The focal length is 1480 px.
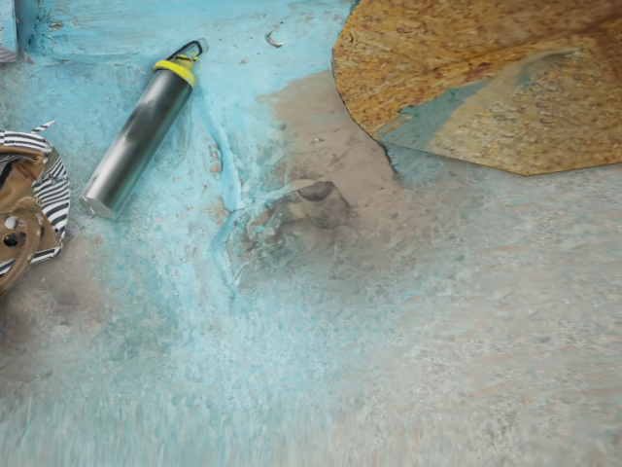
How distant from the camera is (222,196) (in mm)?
2425

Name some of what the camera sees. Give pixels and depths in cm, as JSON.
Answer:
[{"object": "metal water bottle", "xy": [133, 135], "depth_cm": 238.3}]

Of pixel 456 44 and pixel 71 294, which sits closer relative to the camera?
pixel 71 294

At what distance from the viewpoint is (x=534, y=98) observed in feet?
8.32

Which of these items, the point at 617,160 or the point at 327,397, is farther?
the point at 617,160

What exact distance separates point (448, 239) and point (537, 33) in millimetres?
429

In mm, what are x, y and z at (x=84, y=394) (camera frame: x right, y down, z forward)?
(-352, 249, 2296)

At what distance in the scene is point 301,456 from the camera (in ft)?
7.42

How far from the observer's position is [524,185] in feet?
8.15

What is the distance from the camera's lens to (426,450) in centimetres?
229.5

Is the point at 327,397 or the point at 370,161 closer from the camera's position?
the point at 327,397

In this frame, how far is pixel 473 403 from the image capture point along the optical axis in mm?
2335

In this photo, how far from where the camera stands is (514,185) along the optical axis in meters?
2.48

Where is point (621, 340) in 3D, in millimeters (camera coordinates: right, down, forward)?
(505, 173, 2412)

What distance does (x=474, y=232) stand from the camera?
244.1 centimetres

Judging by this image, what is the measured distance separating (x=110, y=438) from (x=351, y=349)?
1.308ft

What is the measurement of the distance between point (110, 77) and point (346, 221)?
1.549 feet

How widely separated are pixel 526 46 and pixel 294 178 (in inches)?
18.99
